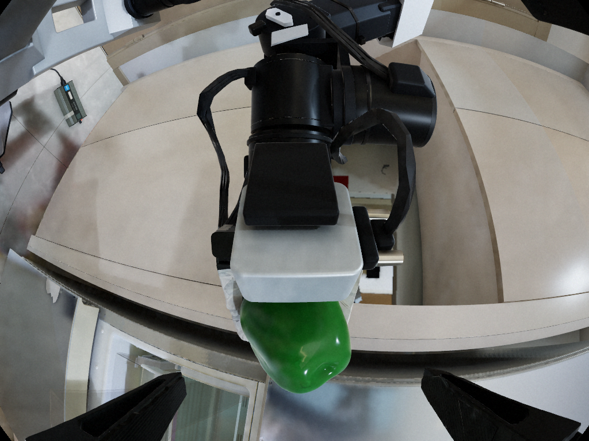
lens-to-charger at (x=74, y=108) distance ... 29 in
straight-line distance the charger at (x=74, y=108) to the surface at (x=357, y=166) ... 55 in
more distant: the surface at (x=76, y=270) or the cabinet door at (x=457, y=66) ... the cabinet door at (x=457, y=66)
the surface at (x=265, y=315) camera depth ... 6 in
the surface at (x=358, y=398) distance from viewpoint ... 8 in
